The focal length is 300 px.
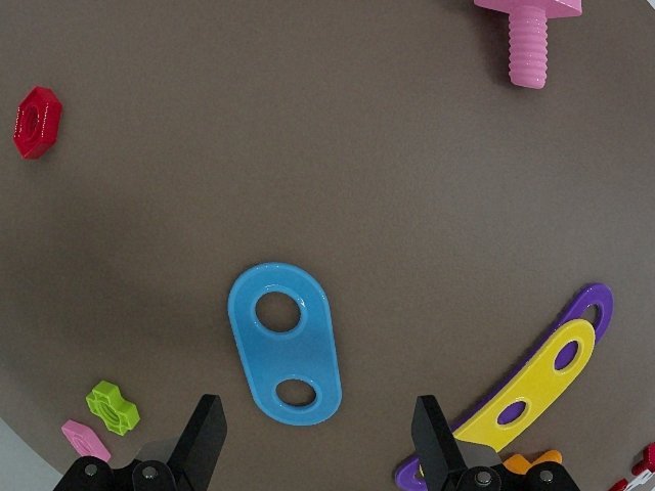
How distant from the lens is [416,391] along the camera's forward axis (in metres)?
0.158

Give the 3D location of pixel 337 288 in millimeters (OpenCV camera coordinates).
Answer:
(5, 21, 146)

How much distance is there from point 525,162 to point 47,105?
0.280 meters

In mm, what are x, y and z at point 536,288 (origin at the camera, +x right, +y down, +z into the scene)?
(119, 25, 143)

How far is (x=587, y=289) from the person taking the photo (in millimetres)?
136

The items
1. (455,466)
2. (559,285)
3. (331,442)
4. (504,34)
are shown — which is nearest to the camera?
(455,466)

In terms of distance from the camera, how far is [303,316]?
144 mm

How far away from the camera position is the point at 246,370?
0.153 meters

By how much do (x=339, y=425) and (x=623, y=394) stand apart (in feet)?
0.895

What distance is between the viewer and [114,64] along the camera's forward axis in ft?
0.408

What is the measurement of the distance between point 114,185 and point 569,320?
282 mm

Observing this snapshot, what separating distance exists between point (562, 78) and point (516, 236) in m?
0.099

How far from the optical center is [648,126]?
0.115 m

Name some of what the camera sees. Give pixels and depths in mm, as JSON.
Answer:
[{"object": "pink nut", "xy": [81, 439], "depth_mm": 176}, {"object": "blue plate", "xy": [254, 344], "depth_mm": 149}, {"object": "long purple plate", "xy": [603, 300], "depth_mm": 138}, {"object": "red hexagonal nut", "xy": [26, 121], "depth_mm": 121}, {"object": "green cross-shaped nut", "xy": [103, 404], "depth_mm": 169}, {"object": "yellow plate", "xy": [540, 390], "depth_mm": 147}]

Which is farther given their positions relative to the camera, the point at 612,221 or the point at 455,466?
the point at 612,221

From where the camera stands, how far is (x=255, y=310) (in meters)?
0.150

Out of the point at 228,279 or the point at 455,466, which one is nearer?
the point at 455,466

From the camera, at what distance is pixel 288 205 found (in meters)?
0.139
